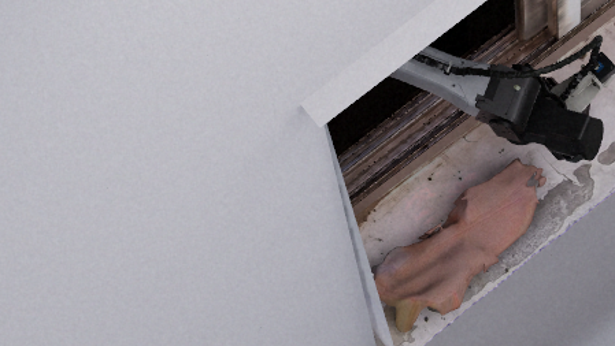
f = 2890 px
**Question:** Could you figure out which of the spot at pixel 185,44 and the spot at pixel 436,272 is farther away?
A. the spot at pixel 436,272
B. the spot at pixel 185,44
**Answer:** A.

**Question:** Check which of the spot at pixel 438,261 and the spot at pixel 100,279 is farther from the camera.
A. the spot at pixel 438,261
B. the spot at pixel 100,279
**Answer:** A.

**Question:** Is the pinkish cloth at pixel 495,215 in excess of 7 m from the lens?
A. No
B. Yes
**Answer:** A.

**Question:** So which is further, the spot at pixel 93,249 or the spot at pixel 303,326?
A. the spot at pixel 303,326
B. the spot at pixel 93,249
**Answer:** A.

